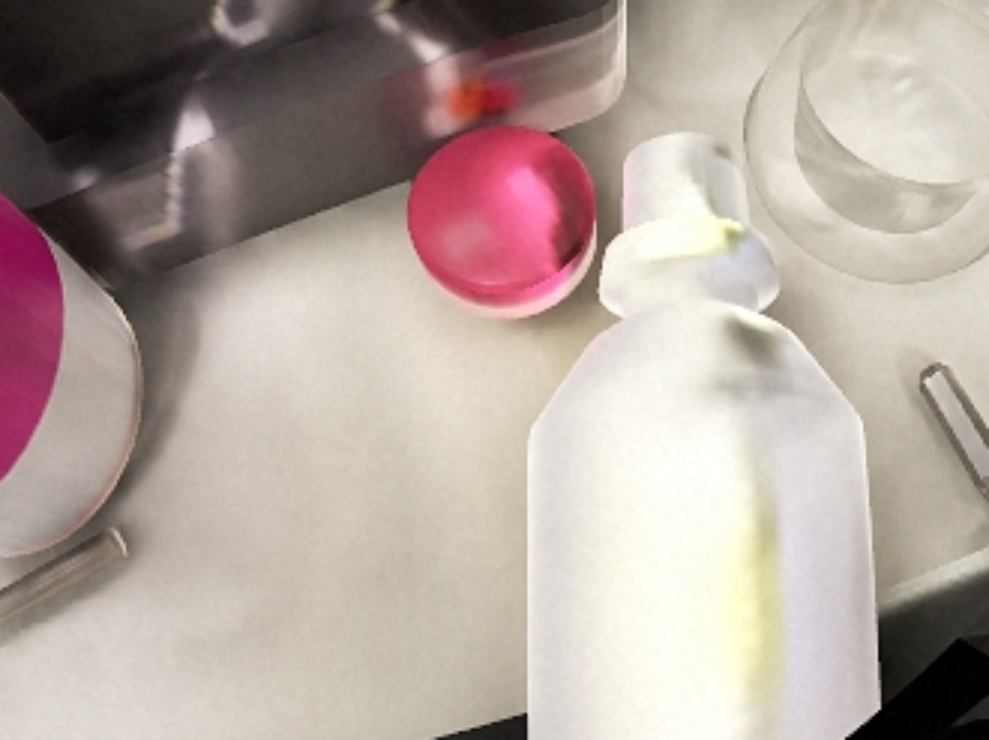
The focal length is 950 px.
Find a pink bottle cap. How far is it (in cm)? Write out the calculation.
Location: (490, 247)
Opposite edges: (501, 125), (501, 320)
Span in pixels = 320 - 125 = 195 px
Physical span ~ 2.3 cm
Distance = focal length * physical span / span in pixels = 950 * 2.3 / 195 = 11.2 cm
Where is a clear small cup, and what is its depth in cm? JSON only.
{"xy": [900, 85], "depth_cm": 12.2}
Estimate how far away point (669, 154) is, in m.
0.090
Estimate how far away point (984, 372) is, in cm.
11.0
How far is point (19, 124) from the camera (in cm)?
9.7
